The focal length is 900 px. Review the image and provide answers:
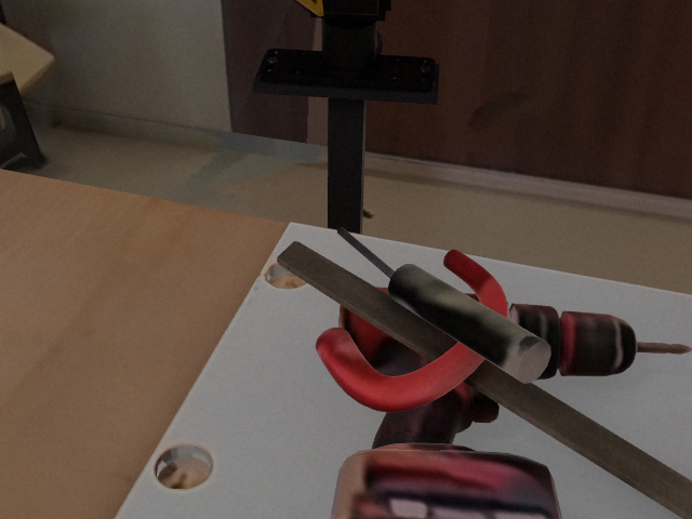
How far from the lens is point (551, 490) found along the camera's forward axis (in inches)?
17.86

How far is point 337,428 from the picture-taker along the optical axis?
596mm

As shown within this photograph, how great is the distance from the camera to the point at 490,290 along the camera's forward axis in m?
0.587

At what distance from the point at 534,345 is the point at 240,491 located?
0.201 meters

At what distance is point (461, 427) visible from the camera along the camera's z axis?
0.569 m

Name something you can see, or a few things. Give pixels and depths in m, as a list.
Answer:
- screwdriver [407,283]: 0.567 m
- hand file [542,416]: 0.551 m

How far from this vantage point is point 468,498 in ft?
1.462

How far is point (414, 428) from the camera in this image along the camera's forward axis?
52.8cm

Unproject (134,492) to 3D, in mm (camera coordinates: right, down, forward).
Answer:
(-129, 142, 552)

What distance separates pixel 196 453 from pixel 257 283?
0.169 metres

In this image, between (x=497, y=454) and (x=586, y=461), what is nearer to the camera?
(x=497, y=454)

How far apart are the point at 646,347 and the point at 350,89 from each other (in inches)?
20.41

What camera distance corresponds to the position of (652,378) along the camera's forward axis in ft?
2.091

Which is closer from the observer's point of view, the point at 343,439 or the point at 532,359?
the point at 532,359

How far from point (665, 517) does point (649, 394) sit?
0.104m

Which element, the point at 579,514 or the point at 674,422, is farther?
the point at 674,422

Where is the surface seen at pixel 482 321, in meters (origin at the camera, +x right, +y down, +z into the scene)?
(0.079, 0.036, 0.523)

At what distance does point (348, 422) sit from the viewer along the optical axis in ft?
1.970
